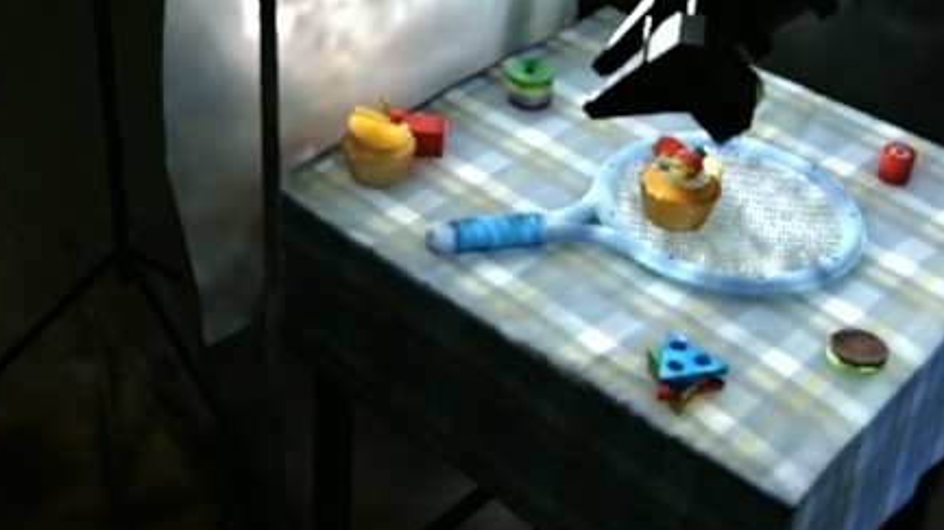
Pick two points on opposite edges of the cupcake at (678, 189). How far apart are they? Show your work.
Physical span ≈ 7.6 cm
Opposite edges: (664, 230), (693, 148)
Apparent span = sqrt((693 - 664)^2 + (230 - 148)^2) = 87 px
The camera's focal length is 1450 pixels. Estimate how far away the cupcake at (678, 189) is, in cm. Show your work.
Depth = focal length * physical span / apparent span = 1450 * 7.6 / 87 = 126.7 cm
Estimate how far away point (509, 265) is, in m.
1.213
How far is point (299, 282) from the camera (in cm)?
132.7
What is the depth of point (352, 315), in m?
1.285
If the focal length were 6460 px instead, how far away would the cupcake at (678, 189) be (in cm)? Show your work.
Depth = focal length * physical span / apparent span = 6460 * 7.6 / 87 = 564.3 cm
